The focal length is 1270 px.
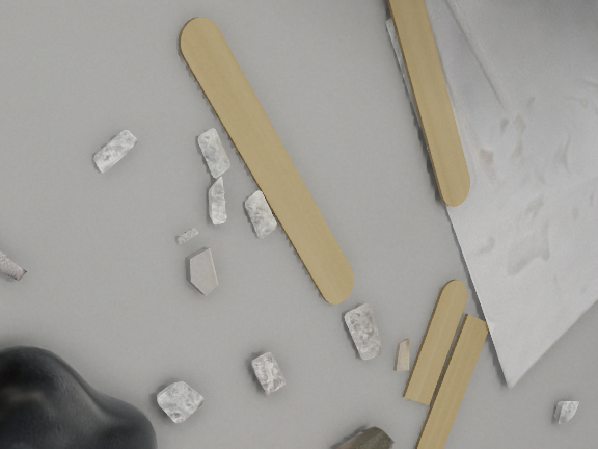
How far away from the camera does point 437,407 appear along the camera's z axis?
0.620 m

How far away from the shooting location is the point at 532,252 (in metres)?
0.641

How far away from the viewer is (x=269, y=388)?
54.3cm

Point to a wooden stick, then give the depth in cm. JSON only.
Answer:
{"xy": [288, 210], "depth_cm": 53.3}

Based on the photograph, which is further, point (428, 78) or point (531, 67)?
point (531, 67)

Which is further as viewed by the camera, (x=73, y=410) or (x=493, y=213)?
(x=493, y=213)

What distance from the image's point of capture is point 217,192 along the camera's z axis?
1.649ft

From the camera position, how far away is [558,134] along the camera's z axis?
2.088ft

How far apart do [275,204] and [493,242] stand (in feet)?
0.465

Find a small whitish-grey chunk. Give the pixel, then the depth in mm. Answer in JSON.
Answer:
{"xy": [181, 399], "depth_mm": 511}

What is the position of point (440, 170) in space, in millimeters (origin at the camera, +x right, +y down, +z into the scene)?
(65, -25, 584)

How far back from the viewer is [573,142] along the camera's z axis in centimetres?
64.5

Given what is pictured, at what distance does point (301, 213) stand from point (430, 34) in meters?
0.101

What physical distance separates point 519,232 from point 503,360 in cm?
6.6

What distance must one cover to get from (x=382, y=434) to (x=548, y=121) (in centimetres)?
17.7

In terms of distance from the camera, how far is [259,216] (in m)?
0.523

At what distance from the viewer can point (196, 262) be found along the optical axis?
1.660 feet

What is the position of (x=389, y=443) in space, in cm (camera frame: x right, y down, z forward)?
(4.2, 10.1, 58.9)

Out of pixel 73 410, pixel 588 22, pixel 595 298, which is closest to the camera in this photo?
pixel 73 410
